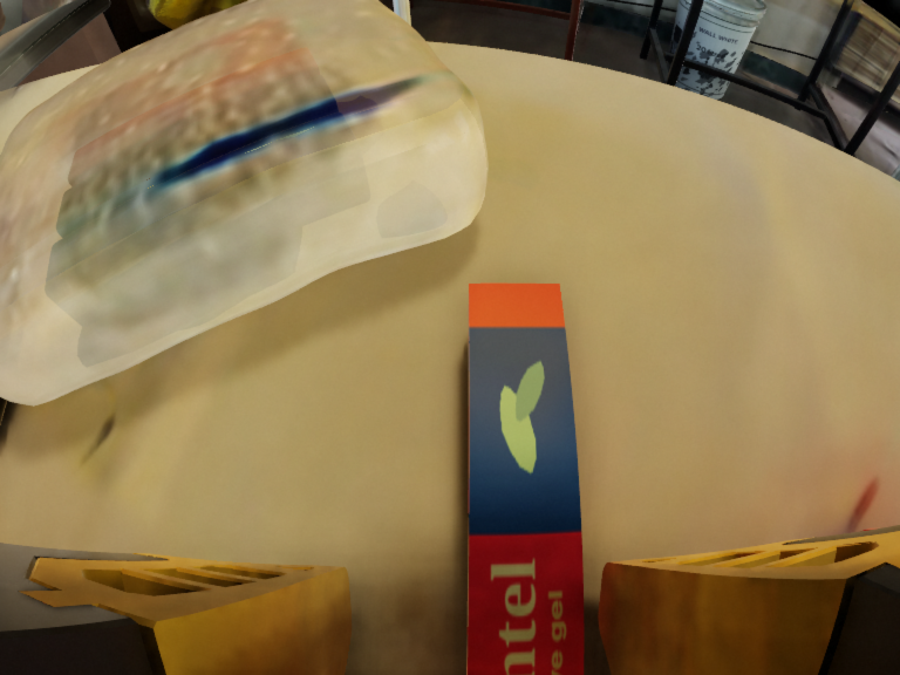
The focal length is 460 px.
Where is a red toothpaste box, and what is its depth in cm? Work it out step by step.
Position in the image: (516, 356)
Endpoints: (468, 479), (578, 479)
Apparent size = 578 − 468 = 110 px
Real size ≈ 2.0 cm
Depth = focal length × real size / apparent size = 460 × 2.0 / 110 = 8.4 cm
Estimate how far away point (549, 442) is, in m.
0.081
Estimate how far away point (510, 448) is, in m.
0.081
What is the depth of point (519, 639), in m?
0.065
